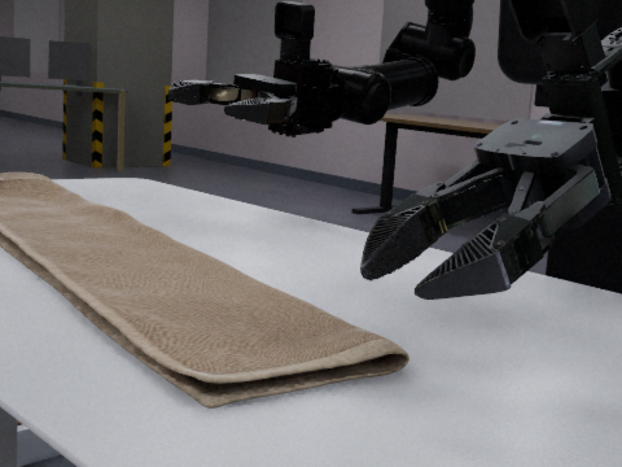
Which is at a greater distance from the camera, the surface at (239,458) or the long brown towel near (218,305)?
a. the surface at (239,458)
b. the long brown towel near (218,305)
b. the long brown towel near (218,305)
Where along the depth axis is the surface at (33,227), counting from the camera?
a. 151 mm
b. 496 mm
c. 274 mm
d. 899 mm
d. 899 mm
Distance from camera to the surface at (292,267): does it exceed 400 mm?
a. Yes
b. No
a. Yes
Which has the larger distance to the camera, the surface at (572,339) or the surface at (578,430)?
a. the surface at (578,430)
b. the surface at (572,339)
b. the surface at (572,339)
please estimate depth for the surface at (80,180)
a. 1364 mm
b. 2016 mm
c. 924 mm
a. 1364 mm
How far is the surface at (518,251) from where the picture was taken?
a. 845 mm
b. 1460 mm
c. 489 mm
c. 489 mm
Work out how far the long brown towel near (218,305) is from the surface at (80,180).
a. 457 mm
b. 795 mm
b. 795 mm
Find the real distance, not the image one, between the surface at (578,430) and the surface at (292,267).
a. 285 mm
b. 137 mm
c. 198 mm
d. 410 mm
d. 410 mm
